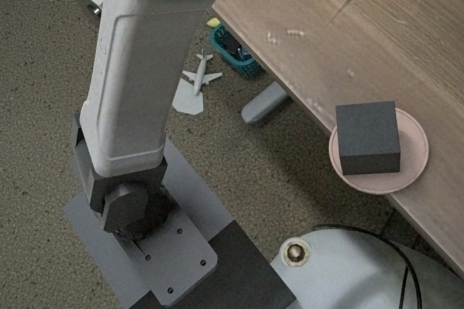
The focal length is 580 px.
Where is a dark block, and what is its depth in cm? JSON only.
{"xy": [374, 140], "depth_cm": 52.1}
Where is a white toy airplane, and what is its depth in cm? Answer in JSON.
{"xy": [197, 78], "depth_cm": 167.5}
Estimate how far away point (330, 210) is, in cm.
142.3
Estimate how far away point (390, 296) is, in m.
0.991
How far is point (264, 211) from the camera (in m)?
1.465
